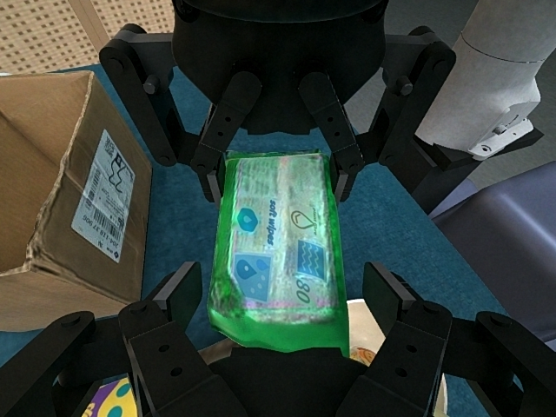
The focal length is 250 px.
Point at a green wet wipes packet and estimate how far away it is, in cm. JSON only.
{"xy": [303, 277], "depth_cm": 13.1}
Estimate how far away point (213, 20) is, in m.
0.086
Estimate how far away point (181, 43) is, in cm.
9.1
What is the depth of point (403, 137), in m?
0.125
